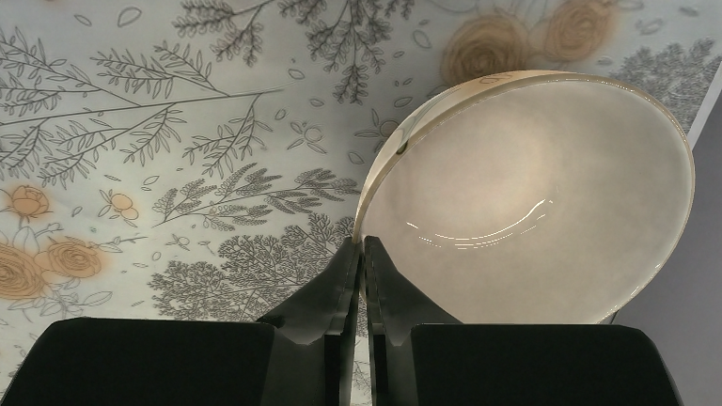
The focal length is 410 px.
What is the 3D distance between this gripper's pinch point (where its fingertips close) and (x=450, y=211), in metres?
0.07

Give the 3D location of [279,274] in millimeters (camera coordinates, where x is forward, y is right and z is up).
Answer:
(244, -49, -43)

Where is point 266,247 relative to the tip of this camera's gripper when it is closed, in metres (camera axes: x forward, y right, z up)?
(0.089, -0.054, -0.016)

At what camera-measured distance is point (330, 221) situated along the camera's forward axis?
0.738ft

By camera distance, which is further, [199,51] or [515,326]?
[199,51]

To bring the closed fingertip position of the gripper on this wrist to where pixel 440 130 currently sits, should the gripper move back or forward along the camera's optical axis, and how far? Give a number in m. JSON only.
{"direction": "forward", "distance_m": 0.033}

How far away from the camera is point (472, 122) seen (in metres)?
0.18

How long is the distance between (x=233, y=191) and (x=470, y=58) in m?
0.13

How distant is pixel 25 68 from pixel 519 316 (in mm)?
239

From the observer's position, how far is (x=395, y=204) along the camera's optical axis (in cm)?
18.9

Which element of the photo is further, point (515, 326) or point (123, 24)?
point (123, 24)

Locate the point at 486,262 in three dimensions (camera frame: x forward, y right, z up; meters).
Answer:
(0.203, 0.063, -0.030)

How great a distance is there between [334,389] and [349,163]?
145 millimetres

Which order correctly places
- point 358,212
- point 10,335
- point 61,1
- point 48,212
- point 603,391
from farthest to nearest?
point 10,335 > point 48,212 > point 61,1 > point 358,212 > point 603,391

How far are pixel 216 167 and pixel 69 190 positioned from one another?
2.97 inches

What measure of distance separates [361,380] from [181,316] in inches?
5.45

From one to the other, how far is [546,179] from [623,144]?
1.66 inches

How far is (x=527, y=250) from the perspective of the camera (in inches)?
7.81

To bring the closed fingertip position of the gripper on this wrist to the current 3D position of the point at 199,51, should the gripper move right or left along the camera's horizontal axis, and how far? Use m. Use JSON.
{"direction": "left", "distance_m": 0.069}

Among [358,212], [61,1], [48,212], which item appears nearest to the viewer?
[358,212]

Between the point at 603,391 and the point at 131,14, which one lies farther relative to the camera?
the point at 131,14

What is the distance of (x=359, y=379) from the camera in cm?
30.6

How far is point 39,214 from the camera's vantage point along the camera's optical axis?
0.21 meters

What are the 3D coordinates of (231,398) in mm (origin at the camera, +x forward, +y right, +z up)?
(29, -9, -14)

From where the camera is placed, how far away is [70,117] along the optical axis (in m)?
0.18

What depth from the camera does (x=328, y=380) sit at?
2.75 inches

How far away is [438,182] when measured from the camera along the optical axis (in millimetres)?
190
